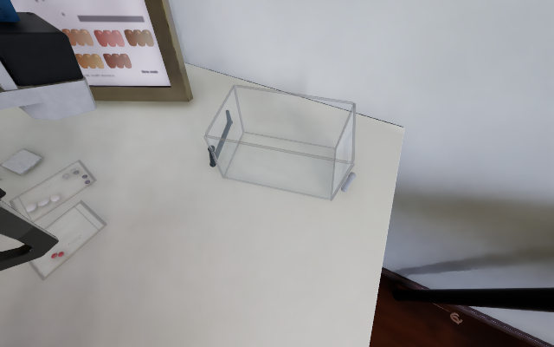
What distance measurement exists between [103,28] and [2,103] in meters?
0.235

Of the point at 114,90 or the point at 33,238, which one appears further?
the point at 114,90

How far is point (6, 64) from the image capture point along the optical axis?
0.091 metres

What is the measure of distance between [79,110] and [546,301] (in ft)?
2.361

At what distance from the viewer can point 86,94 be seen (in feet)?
0.399

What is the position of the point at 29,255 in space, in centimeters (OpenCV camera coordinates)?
(-16.9, 5.6, 13.0)

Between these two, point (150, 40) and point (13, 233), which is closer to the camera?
point (13, 233)

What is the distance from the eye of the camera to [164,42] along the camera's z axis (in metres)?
0.250

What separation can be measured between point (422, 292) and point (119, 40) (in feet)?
3.265

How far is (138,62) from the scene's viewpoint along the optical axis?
271 millimetres

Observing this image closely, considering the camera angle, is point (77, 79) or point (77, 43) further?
point (77, 43)

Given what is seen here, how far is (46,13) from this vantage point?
0.782 ft

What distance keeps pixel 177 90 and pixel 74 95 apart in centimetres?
18.8

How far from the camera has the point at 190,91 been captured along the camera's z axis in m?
0.300

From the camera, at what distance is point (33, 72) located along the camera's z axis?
0.326 ft

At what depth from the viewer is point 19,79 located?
3.81 inches

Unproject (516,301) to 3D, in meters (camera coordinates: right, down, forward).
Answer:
(0.496, 0.265, 0.394)
